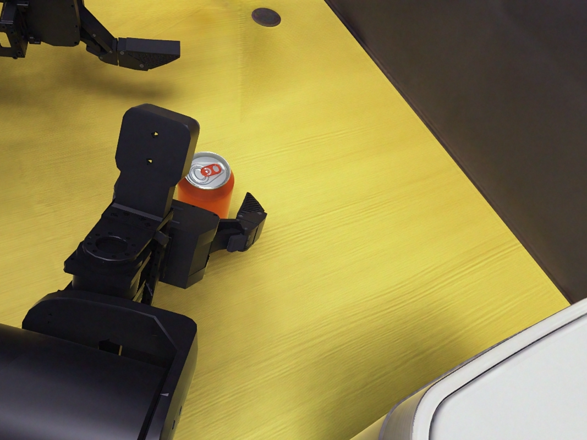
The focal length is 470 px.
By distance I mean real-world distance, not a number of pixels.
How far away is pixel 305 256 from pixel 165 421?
1.386 feet

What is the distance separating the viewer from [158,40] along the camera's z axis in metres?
0.581

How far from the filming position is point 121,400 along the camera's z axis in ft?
0.721

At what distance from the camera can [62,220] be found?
0.584m

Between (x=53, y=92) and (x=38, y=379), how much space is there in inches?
23.36

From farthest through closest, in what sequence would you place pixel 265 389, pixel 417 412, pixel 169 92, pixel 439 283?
pixel 169 92 > pixel 439 283 > pixel 265 389 > pixel 417 412

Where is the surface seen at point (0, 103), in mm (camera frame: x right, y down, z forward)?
(-419, -167, 659)

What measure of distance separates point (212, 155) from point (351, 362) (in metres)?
0.299

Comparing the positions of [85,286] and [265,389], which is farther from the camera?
[265,389]

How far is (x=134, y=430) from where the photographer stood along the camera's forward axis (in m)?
0.213

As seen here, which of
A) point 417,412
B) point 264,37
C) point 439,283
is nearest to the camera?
point 417,412

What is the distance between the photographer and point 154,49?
1.871ft

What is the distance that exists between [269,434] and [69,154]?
1.475 feet

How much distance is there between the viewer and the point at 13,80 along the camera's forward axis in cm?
68.6

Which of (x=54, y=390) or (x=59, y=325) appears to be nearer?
(x=54, y=390)

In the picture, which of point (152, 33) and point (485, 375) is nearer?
point (485, 375)

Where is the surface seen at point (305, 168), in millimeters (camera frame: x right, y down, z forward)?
(18, -80, 718)

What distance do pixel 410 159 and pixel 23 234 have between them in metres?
0.577

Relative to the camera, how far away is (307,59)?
0.860 meters

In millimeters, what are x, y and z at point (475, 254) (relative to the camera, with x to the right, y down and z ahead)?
(269, 51, 699)

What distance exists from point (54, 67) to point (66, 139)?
0.148 metres

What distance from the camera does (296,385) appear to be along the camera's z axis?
21.20 inches

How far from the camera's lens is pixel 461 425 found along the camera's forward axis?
252 millimetres
